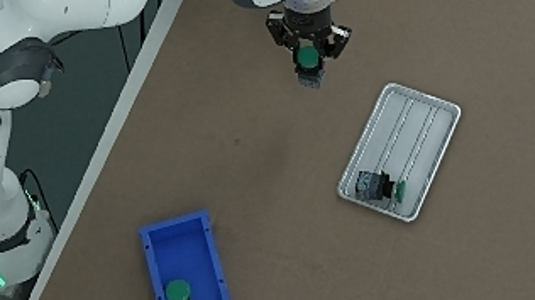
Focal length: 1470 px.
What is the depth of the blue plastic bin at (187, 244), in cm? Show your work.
Physical span ≈ 11.0 cm
Opposite edges: (153, 286), (221, 268)
Apparent span = √((221 − 153)² + (286 − 268)²) = 70 px
Distance = focal length × physical span / apparent span = 1470 × 11.0 / 70 = 231.0 cm
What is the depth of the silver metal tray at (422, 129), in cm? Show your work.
Physical span ≈ 14.2 cm
Opposite edges: (362, 135), (438, 168)
Apparent span = √((438 − 362)² + (168 − 135)²) = 83 px
Distance = focal length × physical span / apparent span = 1470 × 14.2 / 83 = 251.5 cm
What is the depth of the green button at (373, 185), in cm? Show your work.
Physical span ≈ 8.5 cm
Opposite edges: (355, 183), (406, 189)
Apparent span = √((406 − 355)² + (189 − 183)²) = 51 px
Distance = focal length × physical span / apparent span = 1470 × 8.5 / 51 = 245.0 cm
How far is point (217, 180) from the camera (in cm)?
249.5
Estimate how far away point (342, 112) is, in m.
2.553
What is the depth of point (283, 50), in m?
2.626
